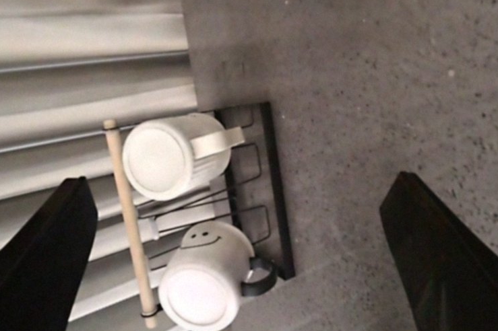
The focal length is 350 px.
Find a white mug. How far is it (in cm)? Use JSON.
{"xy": [205, 262], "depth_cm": 34.6}
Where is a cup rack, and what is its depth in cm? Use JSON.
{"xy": [138, 250], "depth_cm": 39.7}
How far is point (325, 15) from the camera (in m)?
0.309
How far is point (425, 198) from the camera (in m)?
0.098
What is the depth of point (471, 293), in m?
0.080
